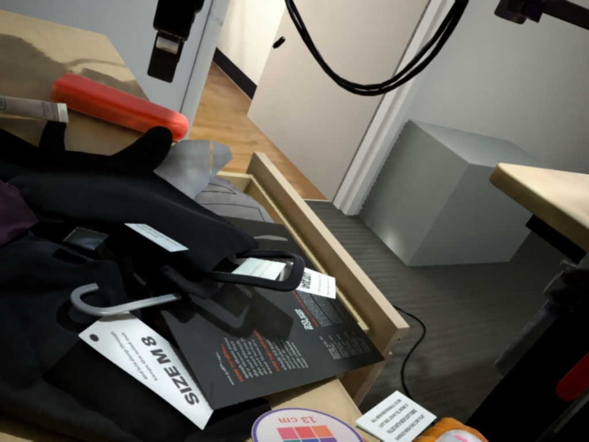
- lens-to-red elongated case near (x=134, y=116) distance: 0.44 m
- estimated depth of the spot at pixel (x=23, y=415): 0.19 m
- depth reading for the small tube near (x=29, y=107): 0.38 m
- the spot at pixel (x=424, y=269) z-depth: 2.18 m
